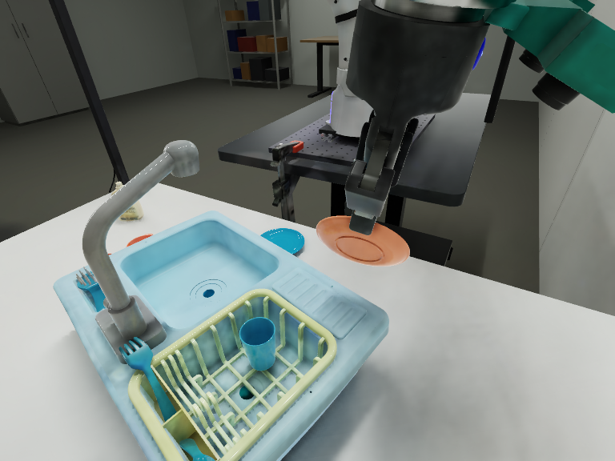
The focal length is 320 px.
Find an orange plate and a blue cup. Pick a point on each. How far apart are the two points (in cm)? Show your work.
Orange plate: pixel (363, 251), depth ≈ 33.7 cm
Blue cup: pixel (261, 347), depth ≈ 35.3 cm
Gap across the image ≈ 15.2 cm
Depth gap = 35.3 − 33.7 = 1.6 cm
Distance = √(gap across the image² + depth gap²) = √(15.2² + 1.6²) = 15.3 cm
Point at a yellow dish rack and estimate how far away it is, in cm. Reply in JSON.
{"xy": [181, 418], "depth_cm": 29.5}
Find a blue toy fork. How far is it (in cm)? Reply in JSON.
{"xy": [134, 360], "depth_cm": 32.1}
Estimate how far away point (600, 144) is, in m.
1.175
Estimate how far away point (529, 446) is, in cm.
35.0
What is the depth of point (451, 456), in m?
0.344
